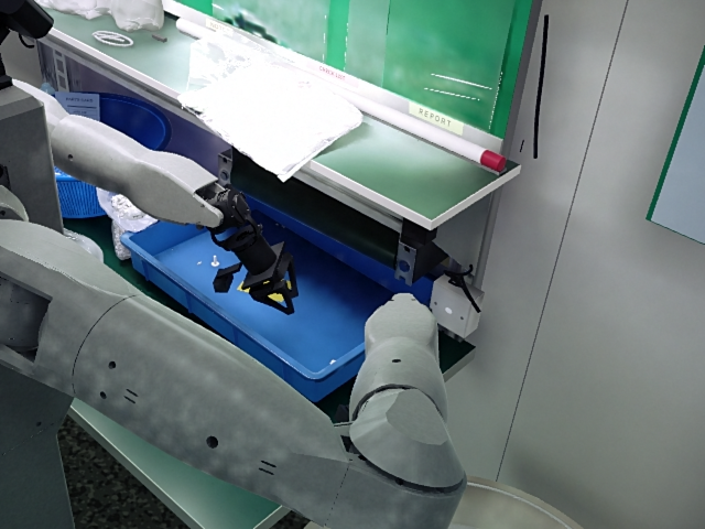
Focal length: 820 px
How far is point [204, 484] from where the picture was taken? Tell me briefly.
=> Estimated at 1.28 metres.
Which is more close to camera, point [296, 301] or point [259, 368]? Tell me briefly.
=> I'd say point [259, 368].
Please tell me the depth of point [94, 191] as seen from the camera. Tell me briefly.
=> Estimated at 1.76 metres.
depth from camera for point [434, 436]
Tell me briefly.
=> I'd say 0.70 metres.
Report the depth value at point [421, 362]. Tell me briefly.
=> It's about 0.89 metres away.
